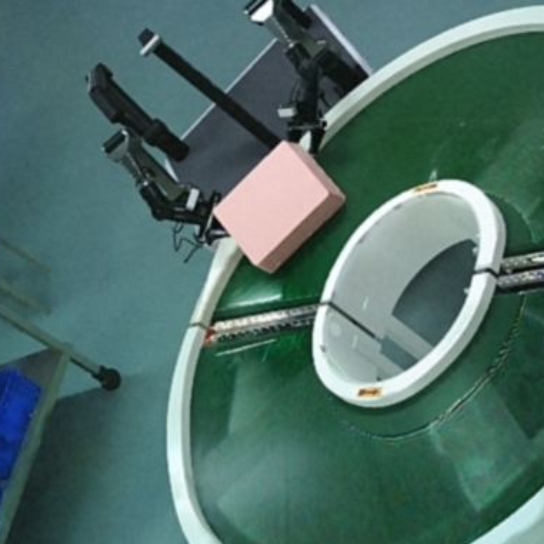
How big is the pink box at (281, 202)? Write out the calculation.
Actual span ~ 31.4 cm
Edge pixels: (238, 245), (319, 166)
Span in pixels = sqrt((319 - 238)**2 + (245 - 166)**2) = 113 px
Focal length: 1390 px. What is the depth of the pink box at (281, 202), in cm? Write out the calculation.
Distance = focal length * actual span / span in pixels = 1390 * 31.4 / 113 = 386.2 cm
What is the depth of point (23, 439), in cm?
523.1
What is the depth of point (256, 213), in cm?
384.7
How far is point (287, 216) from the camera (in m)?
3.808
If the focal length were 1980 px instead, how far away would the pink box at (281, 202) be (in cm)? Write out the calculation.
Distance = focal length * actual span / span in pixels = 1980 * 31.4 / 113 = 550.2 cm
